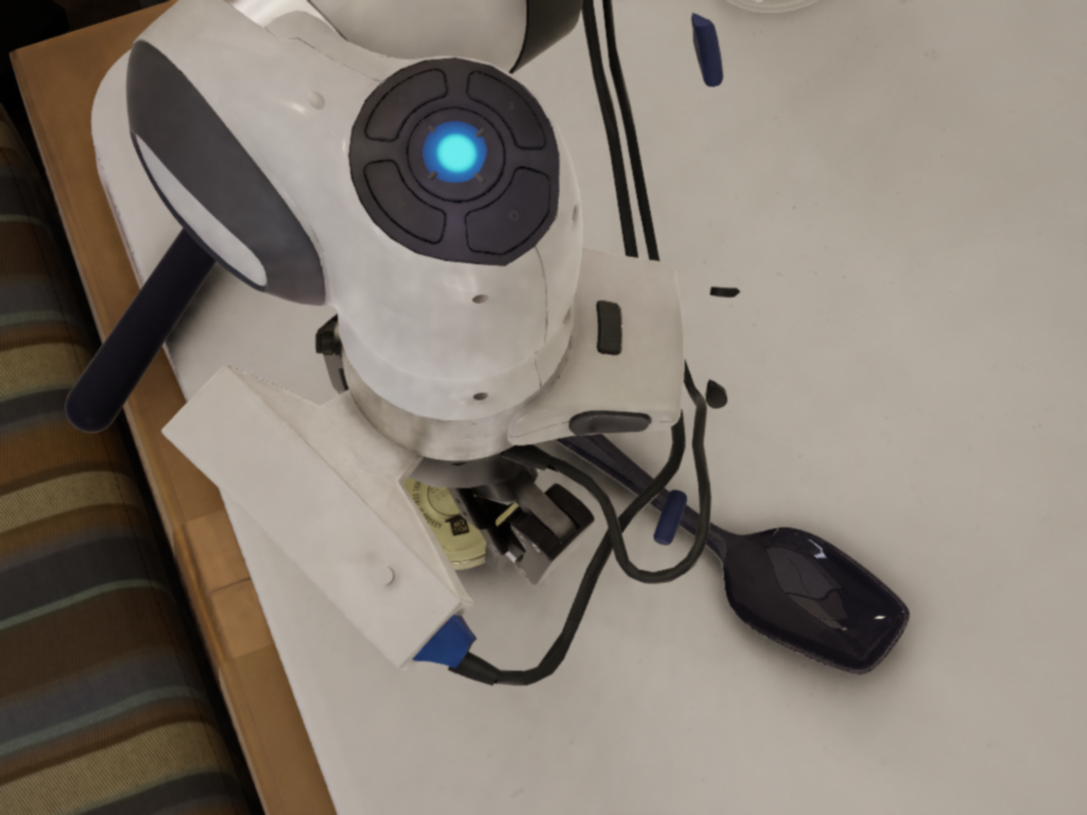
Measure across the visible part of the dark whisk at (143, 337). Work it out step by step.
Real size ≈ 2.3 cm
Edges: (118, 321), (160, 348)
Apparent size = √((160 - 118)² + (348 - 321)²) = 50 px
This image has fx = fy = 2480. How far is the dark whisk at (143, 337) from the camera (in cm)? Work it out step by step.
Depth = focal length · real size / apparent size = 2480 · 2.3 / 50 = 114.1 cm
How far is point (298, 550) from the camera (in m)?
0.94
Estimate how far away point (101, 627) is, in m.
1.16
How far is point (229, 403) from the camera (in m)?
0.95
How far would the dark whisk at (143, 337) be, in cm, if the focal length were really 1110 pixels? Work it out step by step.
Depth = focal length · real size / apparent size = 1110 · 2.3 / 50 = 51.1 cm
